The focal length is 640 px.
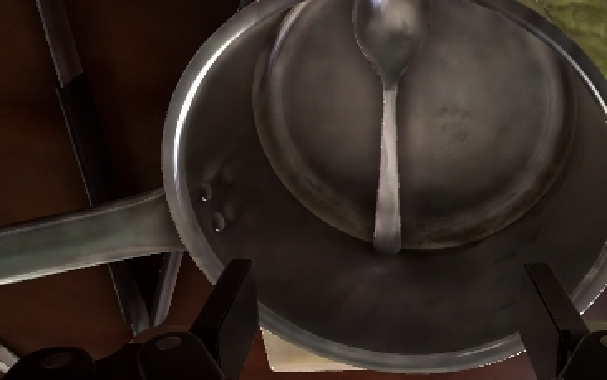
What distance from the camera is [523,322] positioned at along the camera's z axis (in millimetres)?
157

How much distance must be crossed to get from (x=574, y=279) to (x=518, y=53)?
0.091 metres

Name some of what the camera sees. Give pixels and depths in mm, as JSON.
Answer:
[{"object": "utensil", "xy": [68, 83], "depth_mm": 279}, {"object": "teaspoon", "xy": [398, 24], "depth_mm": 247}]

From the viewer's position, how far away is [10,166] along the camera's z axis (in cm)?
32.2

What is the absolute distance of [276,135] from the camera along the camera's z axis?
288 mm

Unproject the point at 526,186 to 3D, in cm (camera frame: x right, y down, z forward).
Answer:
(9.9, -0.1, 27.2)

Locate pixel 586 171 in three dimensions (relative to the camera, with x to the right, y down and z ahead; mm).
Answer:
(105, -7, 224)

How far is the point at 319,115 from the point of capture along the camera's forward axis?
279 millimetres

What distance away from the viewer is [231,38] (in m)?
0.188

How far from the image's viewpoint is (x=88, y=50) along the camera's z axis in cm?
28.8

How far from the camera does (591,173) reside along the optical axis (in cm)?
21.8

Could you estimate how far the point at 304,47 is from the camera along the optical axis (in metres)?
0.264
